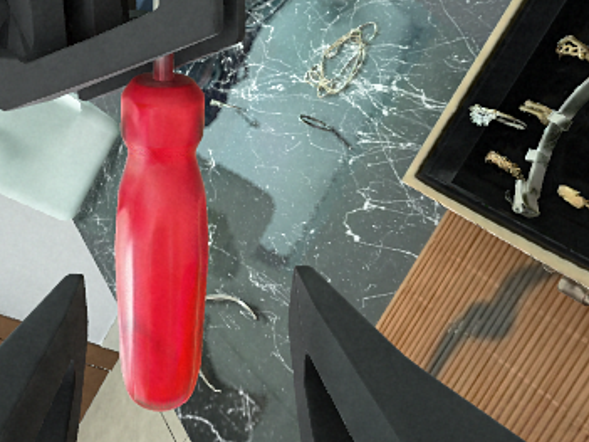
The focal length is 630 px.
[request] The red handled screwdriver at pixel column 151, row 99 nearer to the lens than the silver bracelet at pixel column 537, row 157? Write 1 for yes and 0 for no.
[reply] 1
[request] The surface at column 143, row 89 and the surface at column 445, row 138: which of them is farther from the lens?
[reply] surface at column 445, row 138
[request] When you look at this picture and think about how far things are from the camera, which would you say is nearer, the surface at column 79, row 207 or the surface at column 537, row 294?
[reply] surface at column 537, row 294
[request] I'd like the distance from the camera to the surface at column 484, row 162. Give it in meters. Round it.
[reply] 0.28
[request] Can you tell how far the surface at column 529, row 133 is from the camera (meters)? Round it.
[reply] 0.27
[request] How far away from the viewer does the surface at column 56, row 39 sit (meters)? Round it.
[reply] 0.16
